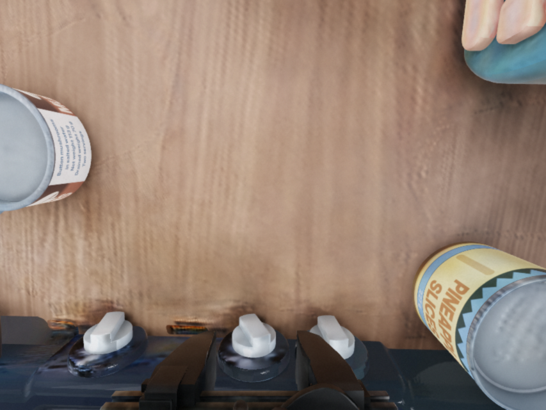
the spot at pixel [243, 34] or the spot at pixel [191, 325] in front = The spot at pixel [243, 34].
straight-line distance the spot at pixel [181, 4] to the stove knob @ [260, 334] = 7.7 inches.
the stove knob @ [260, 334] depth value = 6.4 inches.
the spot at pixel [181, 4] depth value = 6.3 inches.
